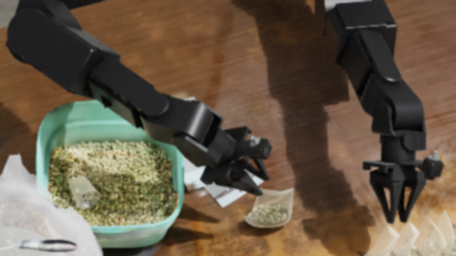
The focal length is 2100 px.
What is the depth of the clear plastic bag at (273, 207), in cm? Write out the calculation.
Real size ≈ 6.6 cm
Edge pixels: (253, 207), (291, 207)
Size in pixels = 291 - 253 = 38 px
Distance from the camera = focal length × real size / size in pixels = 2100 × 6.6 / 38 = 364.7 cm
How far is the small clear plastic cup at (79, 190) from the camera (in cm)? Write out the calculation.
Real size ≈ 5.7 cm
Edge pixels: (71, 180), (92, 205)
Size in pixels = √((92 - 71)² + (205 - 180)²) = 33 px
Distance from the camera = focal length × real size / size in pixels = 2100 × 5.7 / 33 = 362.7 cm
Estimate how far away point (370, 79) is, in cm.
346.1
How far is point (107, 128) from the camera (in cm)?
363.9
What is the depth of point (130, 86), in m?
3.400
